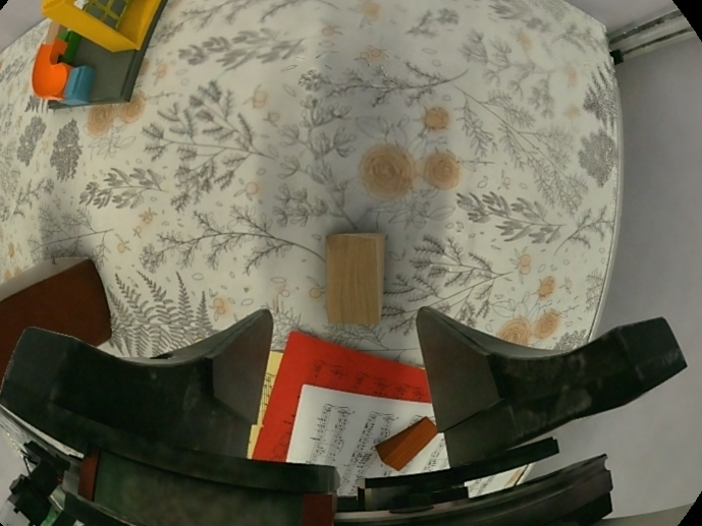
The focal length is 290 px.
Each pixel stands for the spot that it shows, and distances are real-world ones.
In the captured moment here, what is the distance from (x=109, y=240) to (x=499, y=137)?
0.340 metres

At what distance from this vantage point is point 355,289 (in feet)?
0.626

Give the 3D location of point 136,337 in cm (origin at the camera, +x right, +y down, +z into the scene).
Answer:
(-20.3, 7.0, 21.9)

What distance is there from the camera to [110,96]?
6.22 inches

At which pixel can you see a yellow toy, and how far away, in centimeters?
(126, 26), 14.1 centimeters

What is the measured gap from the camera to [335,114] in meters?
0.189

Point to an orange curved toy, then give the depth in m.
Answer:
(59, 90), 0.130 m

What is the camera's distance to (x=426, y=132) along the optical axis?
0.193 metres

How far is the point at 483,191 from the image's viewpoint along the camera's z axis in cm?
20.4

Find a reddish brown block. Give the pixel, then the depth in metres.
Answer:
(399, 445), 0.232 metres

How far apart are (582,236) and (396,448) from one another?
10.31 inches

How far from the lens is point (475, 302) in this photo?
0.223m

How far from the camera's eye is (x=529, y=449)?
0.202 feet

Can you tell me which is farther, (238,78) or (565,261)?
(565,261)

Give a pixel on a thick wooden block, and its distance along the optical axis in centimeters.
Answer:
(361,290), 19.1 centimeters

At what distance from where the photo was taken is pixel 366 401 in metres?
0.234

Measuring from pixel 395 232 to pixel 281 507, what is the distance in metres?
0.197

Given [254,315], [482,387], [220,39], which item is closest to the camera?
[482,387]

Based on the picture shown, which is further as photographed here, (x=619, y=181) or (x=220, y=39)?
(x=619, y=181)

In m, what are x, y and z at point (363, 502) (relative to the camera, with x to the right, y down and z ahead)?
(0.005, 0.079, 0.075)

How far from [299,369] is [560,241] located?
0.253m
